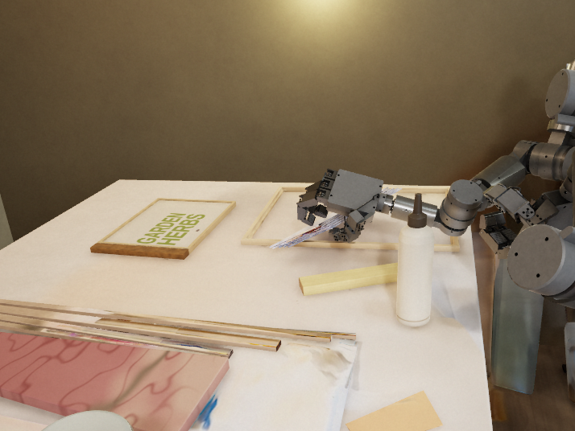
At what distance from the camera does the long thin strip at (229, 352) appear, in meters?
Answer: around 0.89 m
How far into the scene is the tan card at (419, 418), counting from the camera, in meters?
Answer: around 0.77 m
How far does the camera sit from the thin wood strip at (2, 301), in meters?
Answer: around 1.14 m
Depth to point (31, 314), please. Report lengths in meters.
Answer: around 1.07 m
